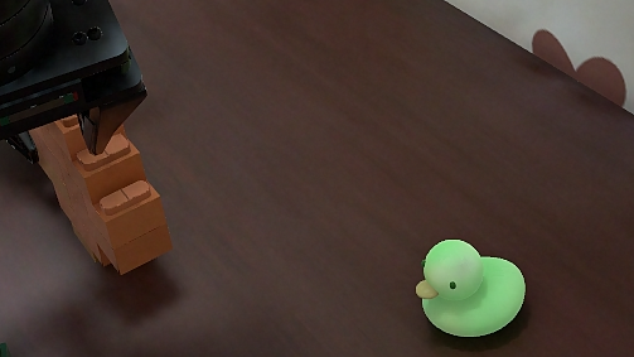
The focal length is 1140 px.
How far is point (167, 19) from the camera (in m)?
0.839
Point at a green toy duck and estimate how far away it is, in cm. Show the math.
Location: (474, 280)
Opposite edges: (423, 273), (516, 314)
Apparent size = √((516 − 423)² + (314 − 273)²) = 102 px
True size ≈ 5.0 cm
Distance = focal length × true size ÷ apparent size = 1140 × 5.0 ÷ 102 = 55.9 cm
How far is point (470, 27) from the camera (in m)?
0.774
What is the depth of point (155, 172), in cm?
69.9
